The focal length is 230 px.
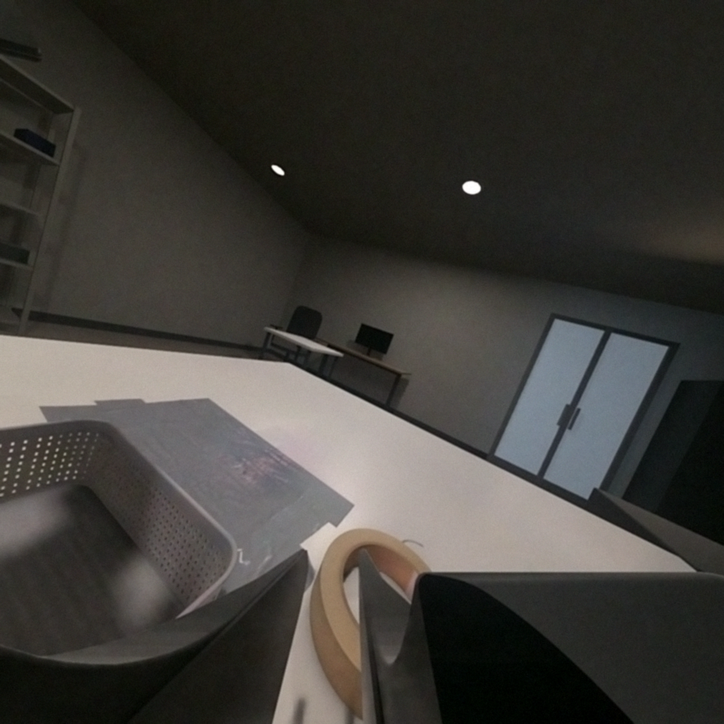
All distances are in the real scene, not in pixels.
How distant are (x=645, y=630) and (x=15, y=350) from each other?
0.628 metres

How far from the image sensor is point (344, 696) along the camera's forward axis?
13.3cm

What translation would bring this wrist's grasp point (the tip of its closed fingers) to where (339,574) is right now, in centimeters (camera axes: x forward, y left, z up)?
(7.6, 0.5, -7.7)

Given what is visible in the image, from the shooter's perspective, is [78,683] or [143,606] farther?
[143,606]

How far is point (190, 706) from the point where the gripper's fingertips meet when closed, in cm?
7.5

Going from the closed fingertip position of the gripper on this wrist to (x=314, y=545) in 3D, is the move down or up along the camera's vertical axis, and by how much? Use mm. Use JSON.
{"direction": "down", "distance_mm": 89}

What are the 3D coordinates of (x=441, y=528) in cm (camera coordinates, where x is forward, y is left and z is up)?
(31.4, -10.8, -22.5)

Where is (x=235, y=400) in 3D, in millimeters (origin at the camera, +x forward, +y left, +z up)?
(458, 249, -76)

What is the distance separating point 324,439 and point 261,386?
0.254 meters

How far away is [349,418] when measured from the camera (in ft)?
1.987

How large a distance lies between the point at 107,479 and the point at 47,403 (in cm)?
18.6

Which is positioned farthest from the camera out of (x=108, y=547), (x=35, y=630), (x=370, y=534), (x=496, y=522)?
(x=496, y=522)

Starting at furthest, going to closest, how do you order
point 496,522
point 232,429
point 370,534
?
1. point 496,522
2. point 232,429
3. point 370,534

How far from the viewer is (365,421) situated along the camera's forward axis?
632mm

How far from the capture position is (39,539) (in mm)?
150

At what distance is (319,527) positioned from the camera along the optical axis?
0.798 feet

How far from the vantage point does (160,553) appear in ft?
0.519

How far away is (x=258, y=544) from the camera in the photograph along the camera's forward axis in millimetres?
202

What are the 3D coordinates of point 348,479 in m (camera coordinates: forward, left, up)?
(0.343, 0.020, -0.174)

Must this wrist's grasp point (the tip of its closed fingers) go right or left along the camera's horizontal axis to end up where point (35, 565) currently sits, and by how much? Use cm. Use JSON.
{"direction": "left", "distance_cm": 18.2}

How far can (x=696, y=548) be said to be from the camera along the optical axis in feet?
2.454

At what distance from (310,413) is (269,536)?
0.329m

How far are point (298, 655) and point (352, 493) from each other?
172mm

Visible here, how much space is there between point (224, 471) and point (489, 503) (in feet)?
1.485

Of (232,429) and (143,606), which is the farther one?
(232,429)

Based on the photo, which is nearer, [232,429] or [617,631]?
[617,631]

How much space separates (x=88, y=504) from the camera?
180mm
